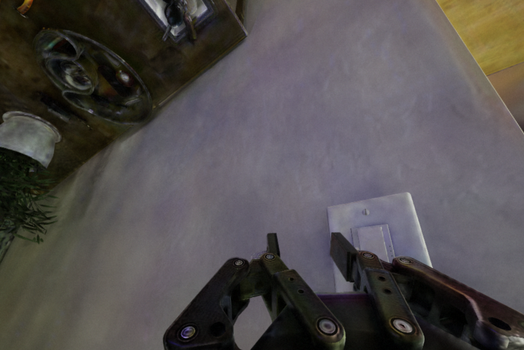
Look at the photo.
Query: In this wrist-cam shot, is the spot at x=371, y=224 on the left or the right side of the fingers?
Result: Right
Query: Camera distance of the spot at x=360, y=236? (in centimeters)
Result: 19.7 cm
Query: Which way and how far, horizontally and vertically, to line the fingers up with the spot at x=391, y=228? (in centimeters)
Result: 8.5 cm to the right, 0.6 cm up
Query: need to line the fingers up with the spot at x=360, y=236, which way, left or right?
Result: Right
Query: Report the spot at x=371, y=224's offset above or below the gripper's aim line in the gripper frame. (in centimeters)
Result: 0.5 cm up
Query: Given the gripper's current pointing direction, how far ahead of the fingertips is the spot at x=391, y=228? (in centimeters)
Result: 1.8 cm
